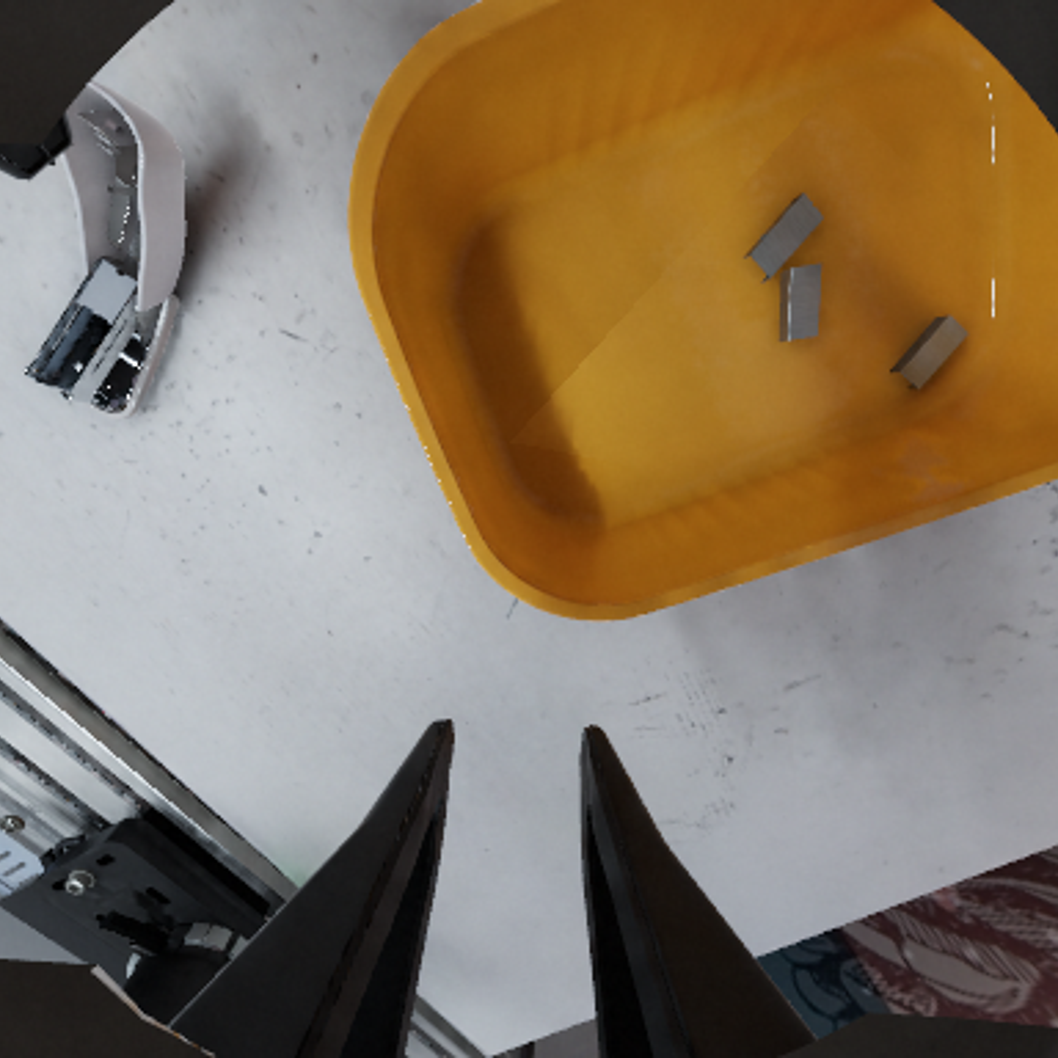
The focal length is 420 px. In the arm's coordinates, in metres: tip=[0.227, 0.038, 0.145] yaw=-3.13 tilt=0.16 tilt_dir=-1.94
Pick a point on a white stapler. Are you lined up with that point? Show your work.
White stapler: pixel (144, 224)
Where the gripper would land: (510, 562)
Gap right in the image ≈ -0.121 m
Gap up in the image ≈ 0.127 m
Image right, in the arm's axes = (cos(yaw), sin(yaw)) = (cos(-3.13), sin(-3.13)) = (-1.000, -0.012)
Image up, in the arm's axes = (-sin(yaw), cos(yaw)) = (0.012, -1.000)
Move = gap right * image right + gap up * image up = -0.121 * (-1.000, -0.012) + 0.127 * (0.012, -1.000) = (0.123, -0.126) m
New position = tip + move = (0.227, 0.038) + (0.123, -0.126) = (0.350, -0.088) m
Length of the move = sqrt(0.123^2 + (-0.126)^2) = 0.176 m
Lined up (within 0.02 m)? 0.176 >= 0.02, so no
